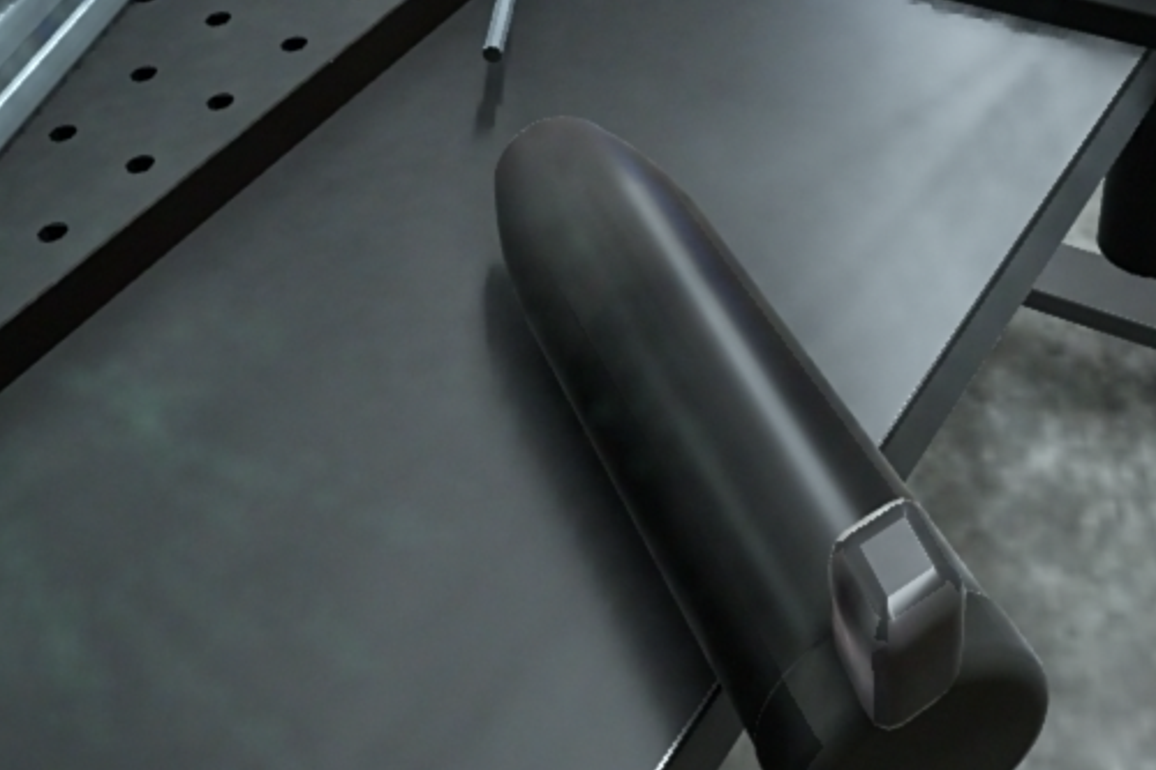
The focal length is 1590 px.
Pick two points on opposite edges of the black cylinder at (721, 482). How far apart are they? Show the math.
Physical size ≈ 3.8 cm
Edges: (638, 527), (852, 414)
Size in the image = √((852 − 638)² + (527 − 414)²) = 242 px
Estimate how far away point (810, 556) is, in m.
0.22
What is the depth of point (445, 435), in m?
0.30
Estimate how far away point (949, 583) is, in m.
0.19
